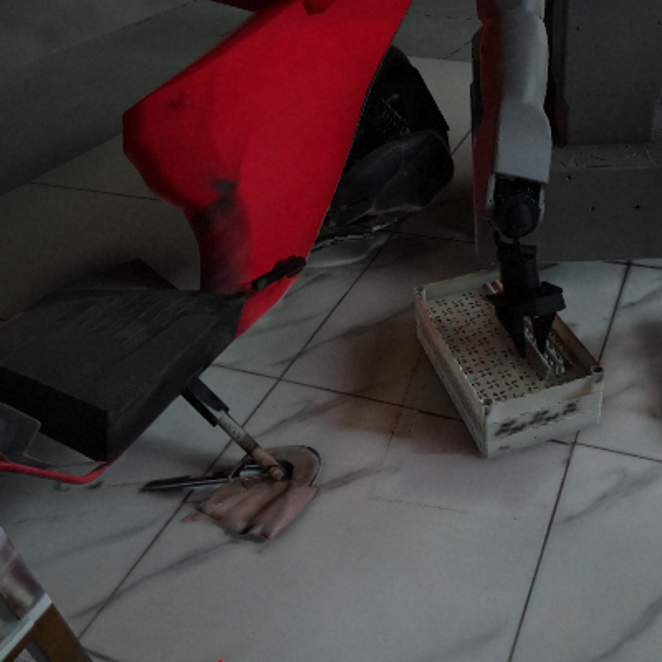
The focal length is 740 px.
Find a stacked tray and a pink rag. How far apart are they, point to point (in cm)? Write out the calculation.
Stacked tray: pixel (596, 378), depth ≈ 107.3 cm
Pink rag: pixel (278, 508), depth ≈ 102.1 cm
Gap in the image plane ≈ 48.3 cm
Depth gap = 107.3 - 102.1 = 5.2 cm
Distance = sqrt(gap in the image plane^2 + depth gap^2) = sqrt(48.3^2 + 5.2^2) = 48.6 cm
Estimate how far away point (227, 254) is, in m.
1.120
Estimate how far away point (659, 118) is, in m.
1.442
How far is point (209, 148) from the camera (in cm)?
105.4
